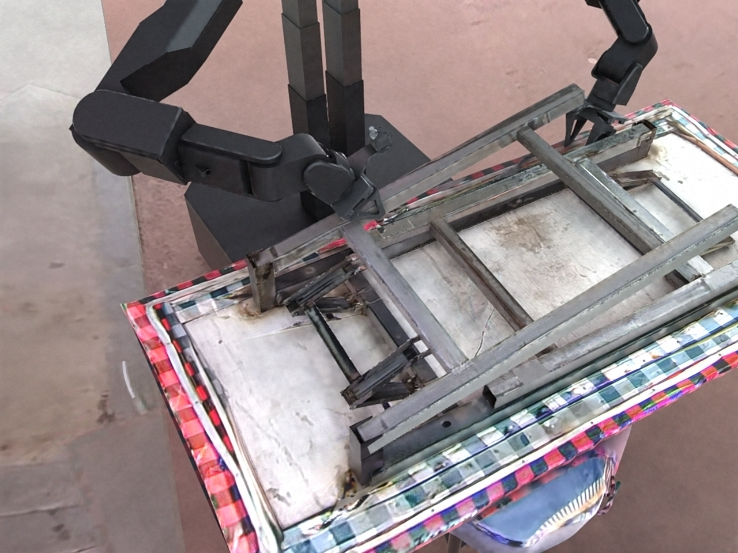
Compute the depth of pixel column 208, row 488 in camera coordinates.
[a] 36.7 centimetres
[b] 100.5 centimetres
[c] 60.7 centimetres
Answer: [b] 100.5 centimetres
Please report the distance between the lens and pixel column 220, row 310.
[a] 232.1 centimetres
[b] 122.4 centimetres
[c] 64.5 centimetres
[d] 34.0 centimetres
Answer: [b] 122.4 centimetres
Camera-wise, pixel column 484, row 202 or pixel column 425, row 320, which is closer?
[a] pixel column 425, row 320
[b] pixel column 484, row 202
Answer: [a] pixel column 425, row 320
When you look at this picture and think about how far things are from the camera, which would you say is nearer, pixel column 530, row 219 or pixel column 103, row 147?
[a] pixel column 103, row 147
[b] pixel column 530, row 219
Answer: [a] pixel column 103, row 147
Determine the distance from pixel column 507, row 507 to pixel column 220, row 310.
[a] 12.0 centimetres
[b] 25.6 centimetres
[c] 54.7 centimetres
Answer: [c] 54.7 centimetres
In this photo, does pixel column 507, row 507 lie less than 53 centimetres from the point the shot was taken from?
[a] No
[b] Yes
Answer: [a] No
